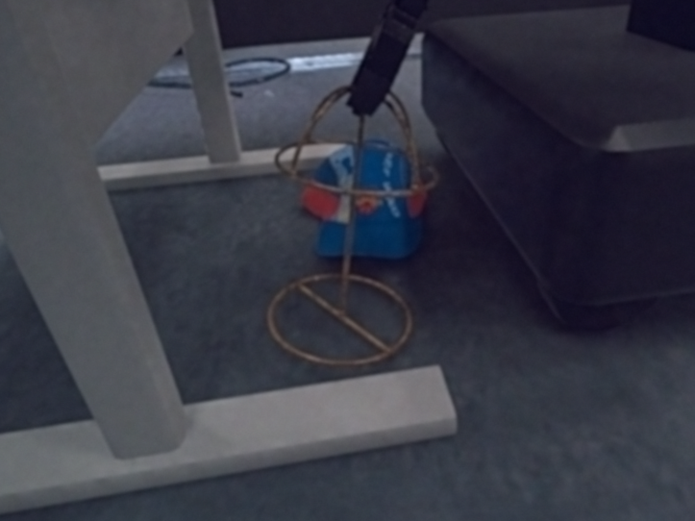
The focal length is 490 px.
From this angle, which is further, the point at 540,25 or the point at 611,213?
the point at 540,25

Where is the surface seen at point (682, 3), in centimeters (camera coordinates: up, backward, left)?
(30.9, -52.1, -40.2)

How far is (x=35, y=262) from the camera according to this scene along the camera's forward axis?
31.7 centimetres

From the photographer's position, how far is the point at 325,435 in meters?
0.439

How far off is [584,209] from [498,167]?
150 millimetres

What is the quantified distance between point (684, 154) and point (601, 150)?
2.62 inches

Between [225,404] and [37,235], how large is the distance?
0.763ft

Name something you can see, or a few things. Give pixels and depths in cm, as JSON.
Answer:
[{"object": "gold wire stand", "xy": [278, 338], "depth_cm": 50.9}]

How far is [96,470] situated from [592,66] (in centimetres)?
61.3

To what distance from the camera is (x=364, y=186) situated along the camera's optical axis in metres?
0.690

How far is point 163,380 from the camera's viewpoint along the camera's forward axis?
40.6 cm

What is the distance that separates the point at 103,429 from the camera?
41.6 centimetres

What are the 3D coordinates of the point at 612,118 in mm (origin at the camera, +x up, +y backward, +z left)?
(121, -384, -224)

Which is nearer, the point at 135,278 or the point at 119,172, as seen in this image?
the point at 135,278

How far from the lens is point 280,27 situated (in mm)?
1762

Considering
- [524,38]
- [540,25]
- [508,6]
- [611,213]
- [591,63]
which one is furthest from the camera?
[508,6]

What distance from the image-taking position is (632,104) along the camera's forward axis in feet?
1.333

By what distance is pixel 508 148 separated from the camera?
48.4cm
